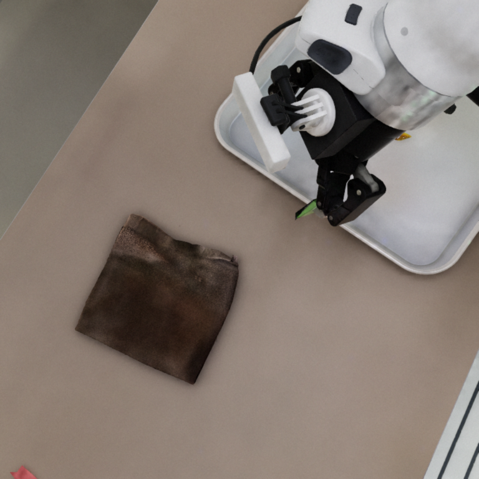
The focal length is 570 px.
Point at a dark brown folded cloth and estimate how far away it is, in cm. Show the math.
Pixel: (153, 279)
Edge pixels: (102, 269), (222, 324)
Span in pixels = √((222 − 102)² + (324 − 269)²) = 132 px
Physical span ≈ 17.0 cm
Depth = focal length × physical span ÷ span in pixels = 570 × 17.0 ÷ 132 = 73.4 cm
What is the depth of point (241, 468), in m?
0.648
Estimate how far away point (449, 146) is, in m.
0.736
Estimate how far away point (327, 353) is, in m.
0.676
